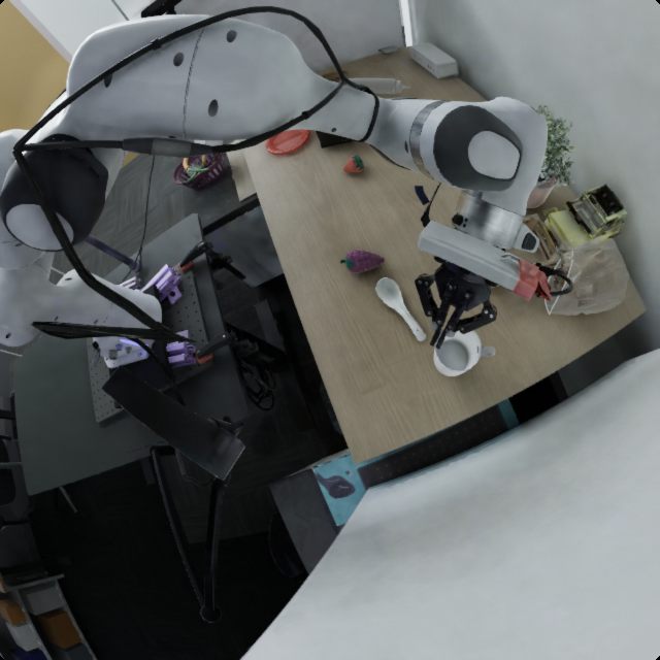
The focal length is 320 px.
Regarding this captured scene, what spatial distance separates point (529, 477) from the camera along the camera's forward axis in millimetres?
268

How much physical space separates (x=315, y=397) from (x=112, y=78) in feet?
4.336

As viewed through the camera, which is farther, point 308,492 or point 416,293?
point 308,492

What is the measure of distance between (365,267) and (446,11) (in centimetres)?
89.9

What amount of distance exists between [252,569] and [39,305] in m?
1.475

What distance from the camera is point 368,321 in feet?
2.022

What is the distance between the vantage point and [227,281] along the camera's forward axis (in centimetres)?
162.9

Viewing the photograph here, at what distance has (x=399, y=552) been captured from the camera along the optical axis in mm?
232

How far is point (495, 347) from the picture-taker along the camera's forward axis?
21.50 inches

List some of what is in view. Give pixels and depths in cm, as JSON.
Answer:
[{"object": "purple basket", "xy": [178, 170], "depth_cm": 102.5}, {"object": "clear plastic bag", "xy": [595, 279], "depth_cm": 44.2}, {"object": "white spoon", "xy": [383, 291], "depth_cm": 61.4}, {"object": "white power outlet box", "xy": [440, 70], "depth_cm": 72.3}]

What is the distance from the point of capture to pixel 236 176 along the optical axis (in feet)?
3.404

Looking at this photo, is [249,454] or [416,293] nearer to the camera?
[416,293]

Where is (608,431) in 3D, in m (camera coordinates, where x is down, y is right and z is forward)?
(0.113, 0.312, 0.248)

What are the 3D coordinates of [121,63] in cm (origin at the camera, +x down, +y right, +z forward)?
(-15.9, -12.4, 11.3)

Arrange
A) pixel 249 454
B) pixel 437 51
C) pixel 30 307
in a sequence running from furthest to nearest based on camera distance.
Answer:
pixel 249 454 > pixel 437 51 > pixel 30 307

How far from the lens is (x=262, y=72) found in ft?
0.539

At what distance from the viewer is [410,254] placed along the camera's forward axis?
631 mm

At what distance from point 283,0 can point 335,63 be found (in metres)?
0.869
